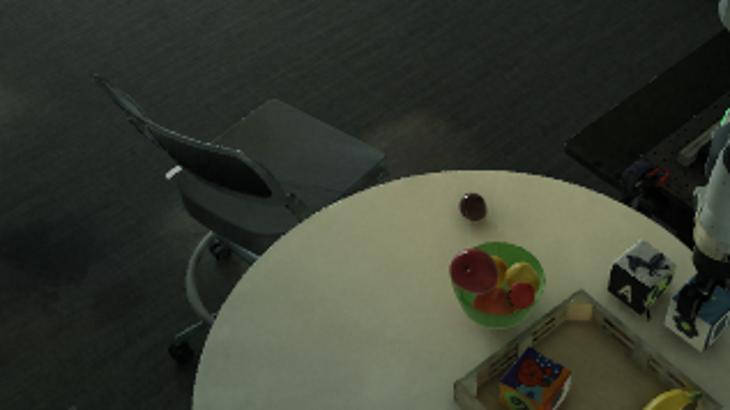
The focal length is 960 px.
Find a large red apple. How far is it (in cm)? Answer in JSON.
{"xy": [464, 268], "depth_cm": 153.9}
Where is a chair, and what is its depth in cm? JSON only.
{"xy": [275, 162], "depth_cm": 249.6}
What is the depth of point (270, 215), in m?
2.36
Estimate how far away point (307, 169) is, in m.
2.48
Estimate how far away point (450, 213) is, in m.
1.78
